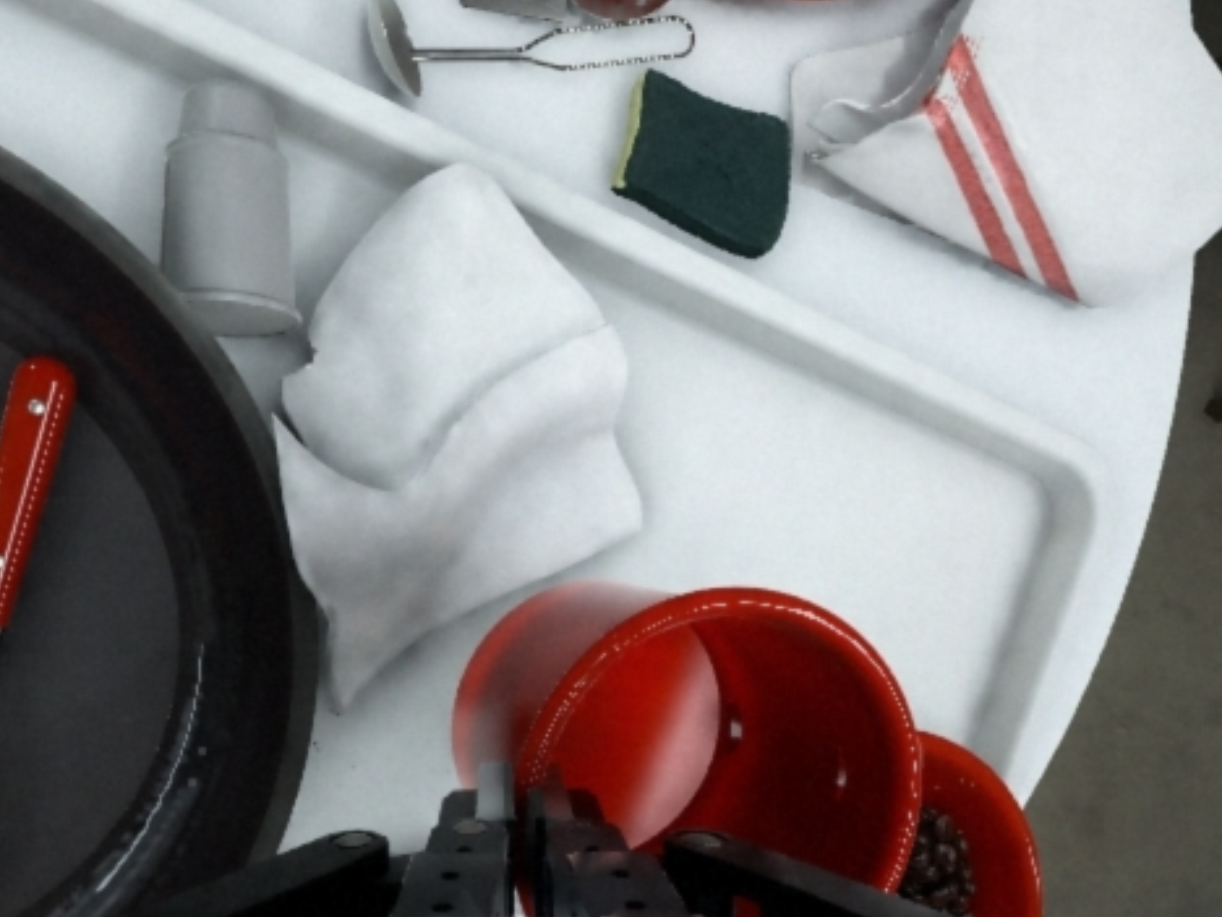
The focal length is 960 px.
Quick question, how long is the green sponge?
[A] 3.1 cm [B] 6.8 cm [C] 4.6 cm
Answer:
B
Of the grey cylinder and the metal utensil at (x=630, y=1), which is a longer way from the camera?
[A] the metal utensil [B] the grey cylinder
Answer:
A
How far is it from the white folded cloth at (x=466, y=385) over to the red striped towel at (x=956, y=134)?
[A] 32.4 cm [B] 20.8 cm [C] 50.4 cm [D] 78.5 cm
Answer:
B
